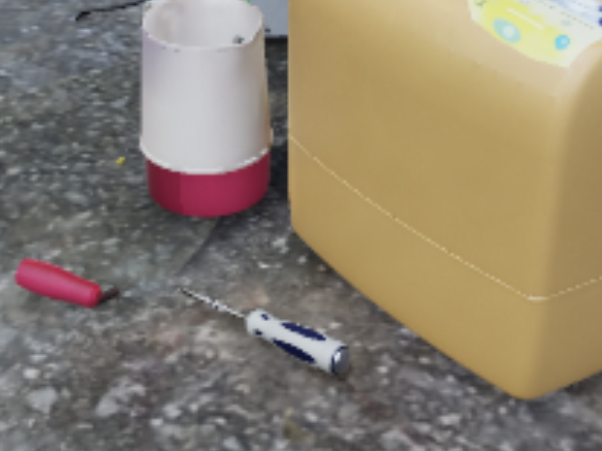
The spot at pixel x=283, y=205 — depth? 155 cm from the camera.
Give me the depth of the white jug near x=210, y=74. Around 144 cm.
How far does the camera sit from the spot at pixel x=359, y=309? The camera is 139 cm from the spot at pixel x=359, y=309.
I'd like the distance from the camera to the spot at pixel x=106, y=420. Maybe 125 cm.
